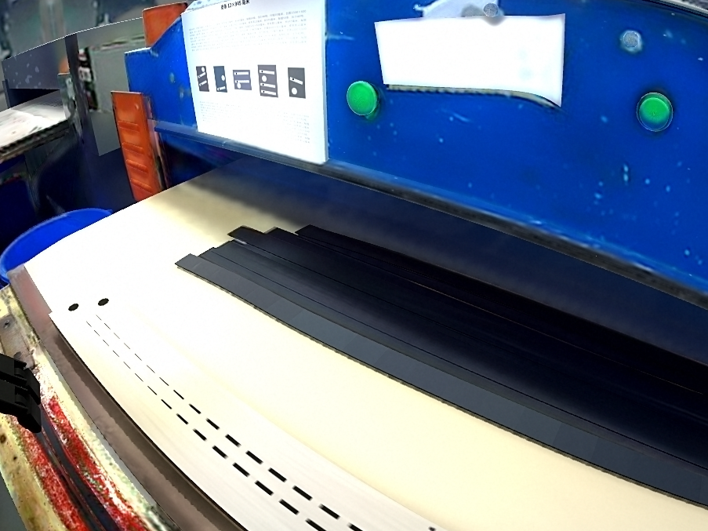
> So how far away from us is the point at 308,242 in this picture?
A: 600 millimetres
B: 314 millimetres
A: 600 millimetres
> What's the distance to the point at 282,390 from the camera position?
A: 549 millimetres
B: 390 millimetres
B: 390 millimetres
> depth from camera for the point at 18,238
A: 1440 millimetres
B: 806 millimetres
A: 1440 millimetres
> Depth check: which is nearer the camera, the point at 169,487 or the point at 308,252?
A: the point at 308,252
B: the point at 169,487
B: the point at 169,487
